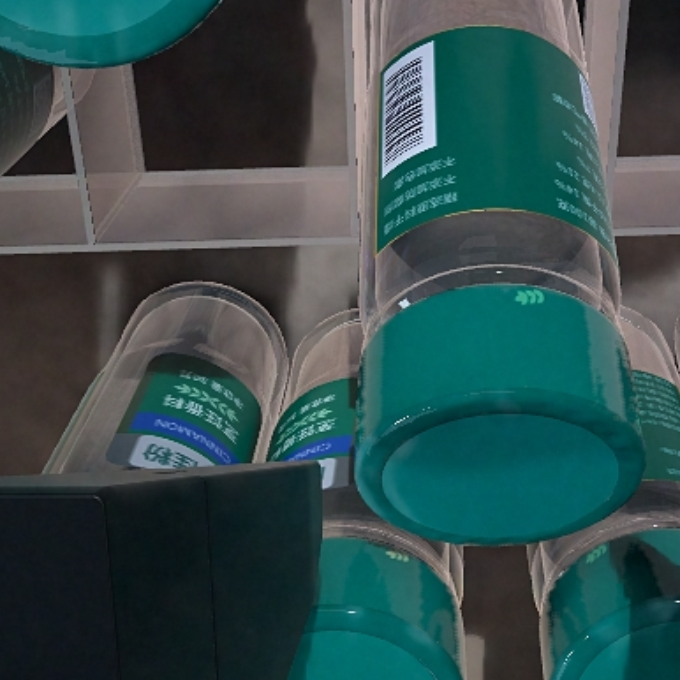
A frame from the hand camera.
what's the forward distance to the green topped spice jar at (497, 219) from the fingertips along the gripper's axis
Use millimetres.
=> roughly 23 mm
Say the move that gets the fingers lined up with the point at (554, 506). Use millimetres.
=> 9 mm right and 9 mm down
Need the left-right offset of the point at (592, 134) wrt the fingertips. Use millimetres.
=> 18 mm right
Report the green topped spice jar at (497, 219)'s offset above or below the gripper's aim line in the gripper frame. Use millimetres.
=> 32 mm up
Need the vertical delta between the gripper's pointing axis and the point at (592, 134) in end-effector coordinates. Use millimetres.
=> 42 mm up
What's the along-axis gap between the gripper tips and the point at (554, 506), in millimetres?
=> roughly 15 mm
